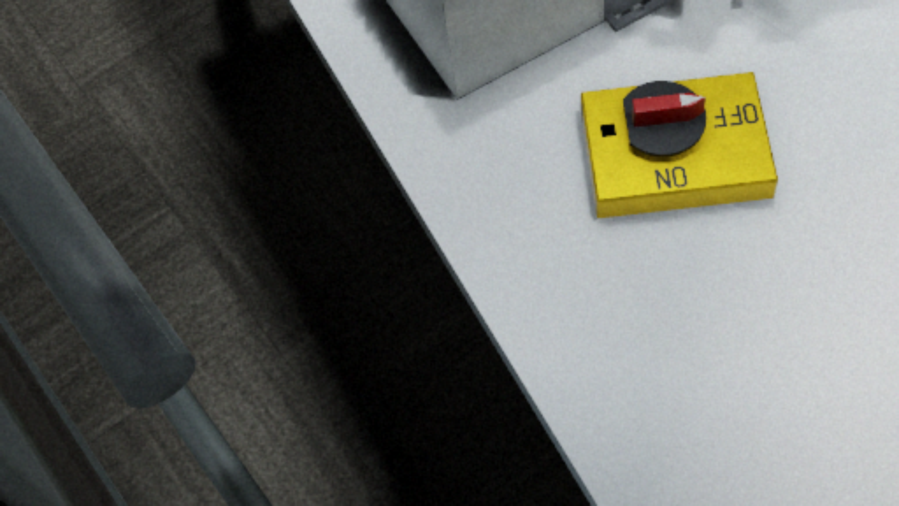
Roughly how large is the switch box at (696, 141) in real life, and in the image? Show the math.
Real size ≈ 14.7 cm
Edge pixels: (586, 154), (767, 133)
Size in the image = √((767 − 586)² + (154 − 133)²) = 182 px
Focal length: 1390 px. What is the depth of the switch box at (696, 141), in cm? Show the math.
Distance from the camera = focal length × real size / size in the image = 1390 × 14.7 / 182 = 112.3 cm
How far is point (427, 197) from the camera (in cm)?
116.9
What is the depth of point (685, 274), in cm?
111.4
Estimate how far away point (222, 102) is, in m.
2.152
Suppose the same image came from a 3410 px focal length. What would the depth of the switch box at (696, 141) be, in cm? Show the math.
Distance from the camera = focal length × real size / size in the image = 3410 × 14.7 / 182 = 275.4 cm
